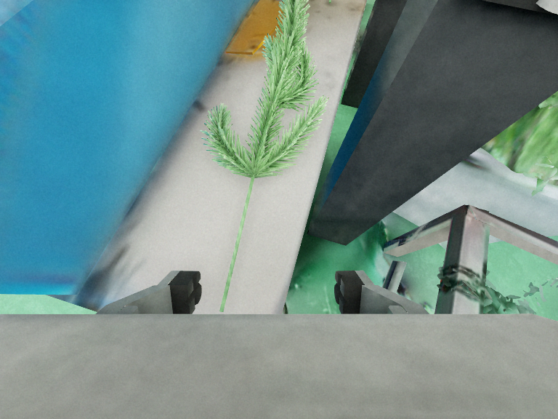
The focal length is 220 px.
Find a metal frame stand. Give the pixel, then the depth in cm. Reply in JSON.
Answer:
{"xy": [474, 230], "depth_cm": 42.0}

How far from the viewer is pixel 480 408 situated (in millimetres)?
44

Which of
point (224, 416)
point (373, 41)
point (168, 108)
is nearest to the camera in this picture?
point (224, 416)

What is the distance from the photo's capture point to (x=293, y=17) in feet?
0.617

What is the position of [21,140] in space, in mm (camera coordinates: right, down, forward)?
(-113, -30, 96)

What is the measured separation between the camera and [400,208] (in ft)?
2.499

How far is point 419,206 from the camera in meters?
0.700

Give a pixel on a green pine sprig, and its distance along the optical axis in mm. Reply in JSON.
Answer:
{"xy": [281, 68], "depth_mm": 186}

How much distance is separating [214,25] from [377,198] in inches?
15.22

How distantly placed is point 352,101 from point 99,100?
107.2 cm

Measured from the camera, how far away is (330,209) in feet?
1.817

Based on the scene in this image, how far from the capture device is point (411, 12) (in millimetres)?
244

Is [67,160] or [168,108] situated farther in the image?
[168,108]

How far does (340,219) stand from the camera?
0.591 m

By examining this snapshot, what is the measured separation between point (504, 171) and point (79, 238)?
0.627 m

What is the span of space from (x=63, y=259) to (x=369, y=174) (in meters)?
0.397

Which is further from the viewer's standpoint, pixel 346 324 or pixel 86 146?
pixel 86 146

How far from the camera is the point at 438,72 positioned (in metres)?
0.219

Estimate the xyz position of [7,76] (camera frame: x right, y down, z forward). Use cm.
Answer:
(-10.8, -5.3, 8.7)
